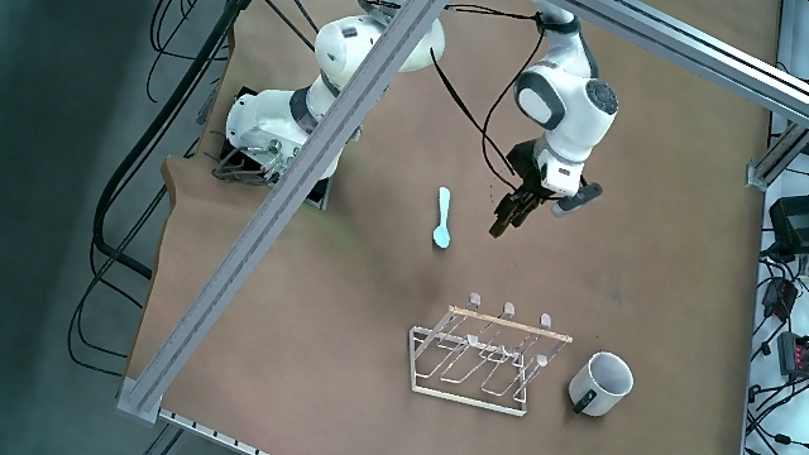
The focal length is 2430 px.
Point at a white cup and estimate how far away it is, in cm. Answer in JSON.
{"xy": [609, 383], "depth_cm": 454.7}
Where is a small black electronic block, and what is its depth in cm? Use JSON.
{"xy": [766, 300], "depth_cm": 491.8}
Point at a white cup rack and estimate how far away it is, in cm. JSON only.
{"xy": [545, 317], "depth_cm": 437.5}
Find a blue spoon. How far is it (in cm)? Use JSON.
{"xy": [444, 239], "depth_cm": 460.0}
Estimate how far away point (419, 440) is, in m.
4.294
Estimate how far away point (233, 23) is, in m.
4.557
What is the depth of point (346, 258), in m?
4.465
